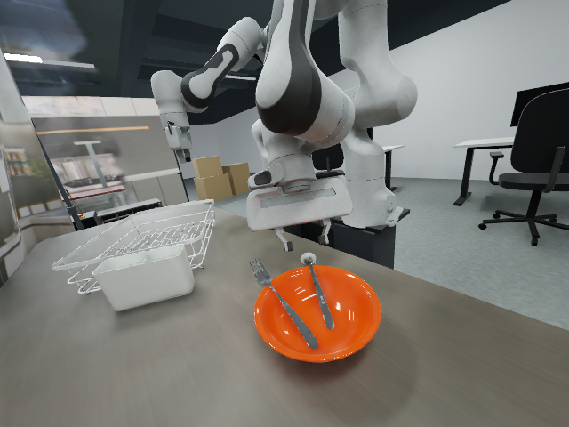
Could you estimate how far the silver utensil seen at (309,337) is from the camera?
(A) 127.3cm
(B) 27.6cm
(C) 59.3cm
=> B
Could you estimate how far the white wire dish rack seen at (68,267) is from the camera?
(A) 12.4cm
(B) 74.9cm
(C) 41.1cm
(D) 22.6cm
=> C
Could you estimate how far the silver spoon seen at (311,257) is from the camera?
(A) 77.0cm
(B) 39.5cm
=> B
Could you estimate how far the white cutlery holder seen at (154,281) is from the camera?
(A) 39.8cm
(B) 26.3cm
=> A
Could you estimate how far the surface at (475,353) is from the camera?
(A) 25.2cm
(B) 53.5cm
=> A
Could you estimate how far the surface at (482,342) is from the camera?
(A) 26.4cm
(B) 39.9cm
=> A
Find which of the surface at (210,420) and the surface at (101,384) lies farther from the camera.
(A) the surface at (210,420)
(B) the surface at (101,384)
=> B
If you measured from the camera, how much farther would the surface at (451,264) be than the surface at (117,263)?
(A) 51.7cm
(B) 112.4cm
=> B
